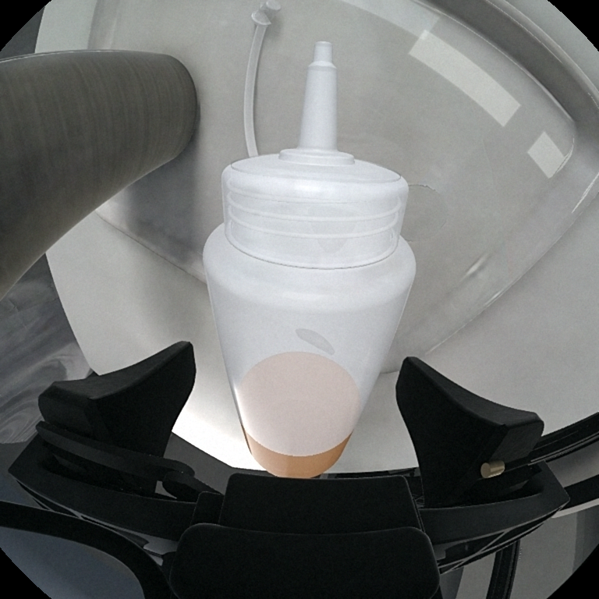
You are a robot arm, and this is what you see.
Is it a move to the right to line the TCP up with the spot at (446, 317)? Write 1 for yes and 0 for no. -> 1
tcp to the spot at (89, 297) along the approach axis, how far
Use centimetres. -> Along where the gripper points, the separation between its tips and the spot at (89, 297) is 16.5 cm.
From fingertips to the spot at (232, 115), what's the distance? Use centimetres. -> The straight-line distance between the gripper tips and the spot at (232, 115) is 11.6 cm.
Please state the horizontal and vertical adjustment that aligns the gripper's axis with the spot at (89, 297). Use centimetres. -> The in-plane displacement from the gripper axis to the spot at (89, 297) amounts to 28.7 cm left and 2.4 cm down.
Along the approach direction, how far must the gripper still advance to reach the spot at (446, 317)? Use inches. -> The approach depth from the fingertips to the spot at (446, 317) is about 0.2 in.
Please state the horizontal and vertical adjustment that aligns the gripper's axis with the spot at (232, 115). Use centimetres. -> The sideways and vertical offset from the gripper's axis to the spot at (232, 115) is 2.8 cm left and 11.2 cm up.
